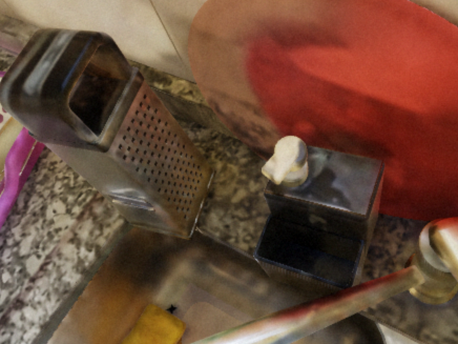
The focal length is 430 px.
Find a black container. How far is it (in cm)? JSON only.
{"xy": [340, 204], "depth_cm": 32.8}
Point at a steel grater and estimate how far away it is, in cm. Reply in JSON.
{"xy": [73, 76], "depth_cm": 27.9}
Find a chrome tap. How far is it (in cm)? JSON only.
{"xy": [325, 312], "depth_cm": 29.9}
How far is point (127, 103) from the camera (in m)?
0.328
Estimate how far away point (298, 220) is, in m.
0.366
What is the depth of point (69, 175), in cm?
52.3
